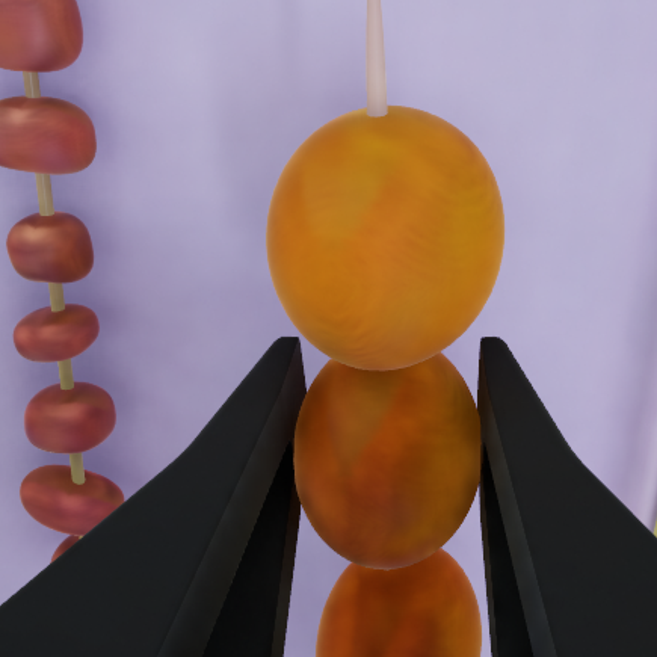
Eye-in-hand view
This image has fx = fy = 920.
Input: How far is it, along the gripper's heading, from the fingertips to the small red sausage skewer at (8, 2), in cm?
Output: roughly 4.1 centimeters
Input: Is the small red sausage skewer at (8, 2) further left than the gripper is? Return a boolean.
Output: true
